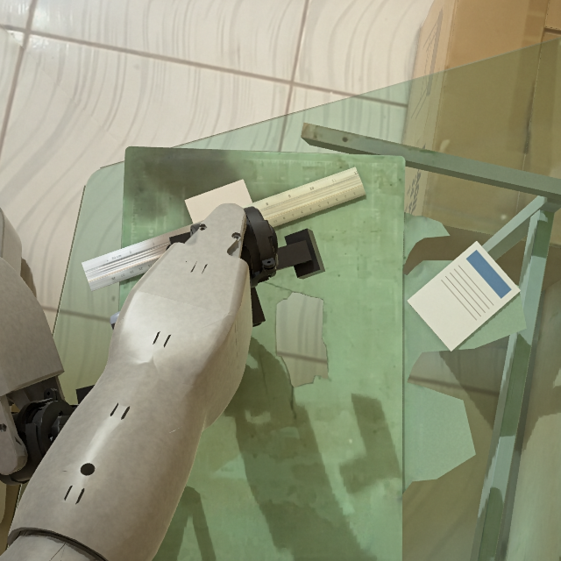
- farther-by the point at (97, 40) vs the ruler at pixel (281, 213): 79 centimetres
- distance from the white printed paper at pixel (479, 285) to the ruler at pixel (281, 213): 22 centimetres
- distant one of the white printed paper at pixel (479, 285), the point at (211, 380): the white printed paper at pixel (479, 285)
